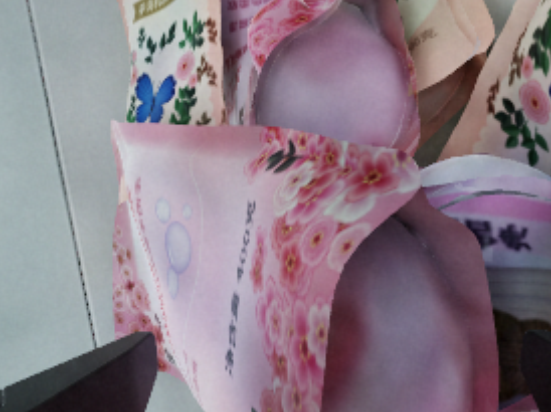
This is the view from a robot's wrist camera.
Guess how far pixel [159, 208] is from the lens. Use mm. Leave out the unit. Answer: 172
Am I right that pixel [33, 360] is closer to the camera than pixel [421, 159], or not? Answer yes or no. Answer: No
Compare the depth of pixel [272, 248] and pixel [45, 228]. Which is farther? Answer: pixel [45, 228]
